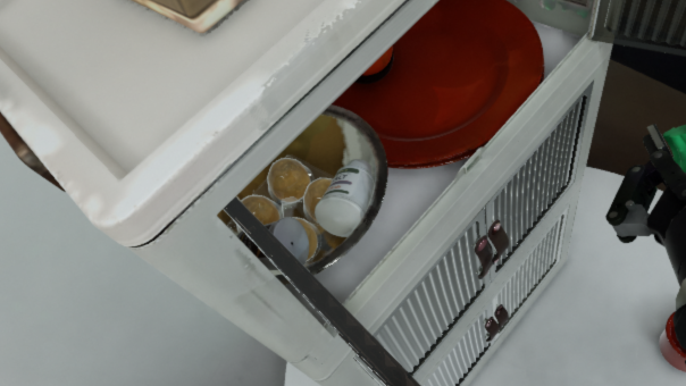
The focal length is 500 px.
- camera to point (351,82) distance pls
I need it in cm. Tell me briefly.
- 25.9 centimetres, roughly.
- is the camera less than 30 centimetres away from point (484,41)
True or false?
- false
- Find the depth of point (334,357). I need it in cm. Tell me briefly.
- Depth: 41.9 centimetres.
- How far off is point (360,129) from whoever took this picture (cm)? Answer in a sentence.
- The camera is 46.6 centimetres from point (360,129).
